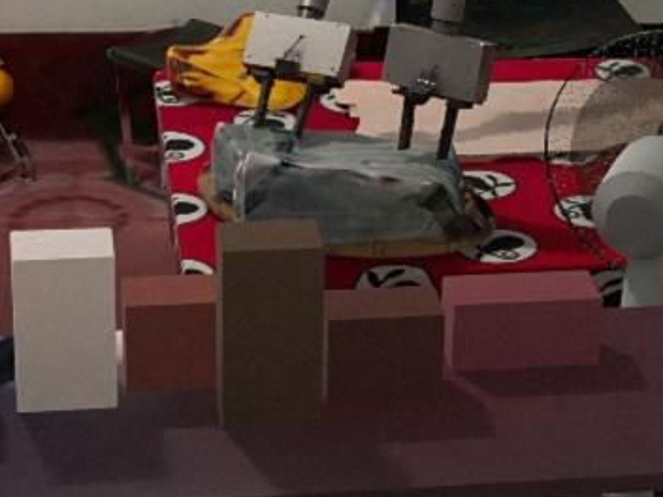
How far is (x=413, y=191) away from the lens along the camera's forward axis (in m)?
3.227

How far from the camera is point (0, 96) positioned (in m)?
4.721

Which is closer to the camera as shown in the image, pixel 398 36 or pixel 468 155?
pixel 398 36

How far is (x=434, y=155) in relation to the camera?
3377mm

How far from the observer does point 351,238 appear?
3233mm

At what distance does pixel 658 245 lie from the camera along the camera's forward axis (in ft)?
9.134

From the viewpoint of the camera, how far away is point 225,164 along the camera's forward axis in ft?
10.905

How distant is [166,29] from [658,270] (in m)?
2.198

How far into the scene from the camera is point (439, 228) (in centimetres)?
325.4

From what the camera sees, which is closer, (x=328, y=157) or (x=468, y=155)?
(x=328, y=157)

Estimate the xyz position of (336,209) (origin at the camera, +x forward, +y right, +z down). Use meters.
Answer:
(3.211, 0.006, -0.053)

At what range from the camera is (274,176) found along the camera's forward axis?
3.179 metres

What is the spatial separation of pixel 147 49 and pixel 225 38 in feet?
2.828

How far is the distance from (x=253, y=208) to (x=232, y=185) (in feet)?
0.418

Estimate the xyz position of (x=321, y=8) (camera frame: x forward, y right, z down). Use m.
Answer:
(3.428, -0.015, -0.350)

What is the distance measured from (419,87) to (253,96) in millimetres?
535

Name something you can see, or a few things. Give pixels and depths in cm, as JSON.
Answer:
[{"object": "folded patterned clothing", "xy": [475, 228], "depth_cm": 328.6}, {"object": "dark green folding stool", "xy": [149, 63], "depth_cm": 466.0}]
